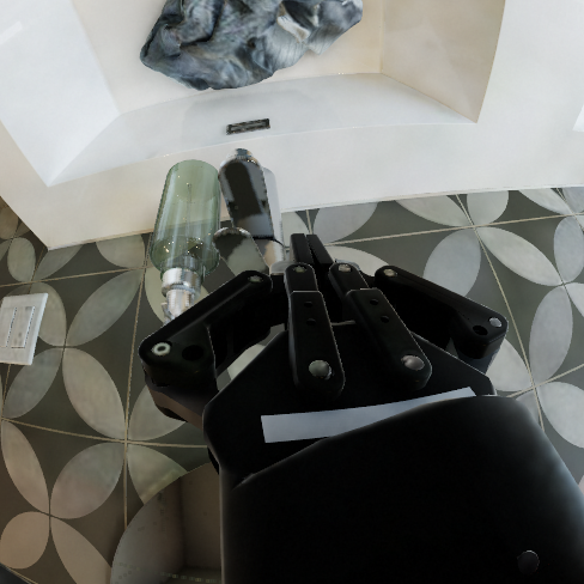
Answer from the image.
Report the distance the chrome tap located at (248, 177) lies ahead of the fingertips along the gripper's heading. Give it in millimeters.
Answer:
92 mm.
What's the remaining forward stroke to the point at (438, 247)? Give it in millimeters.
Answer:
160 mm.
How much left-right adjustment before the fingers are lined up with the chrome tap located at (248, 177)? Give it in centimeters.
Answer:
2.8 cm to the left.
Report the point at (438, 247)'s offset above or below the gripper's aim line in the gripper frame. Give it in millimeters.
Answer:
84 mm down.
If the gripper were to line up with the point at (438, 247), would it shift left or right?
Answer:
Right.
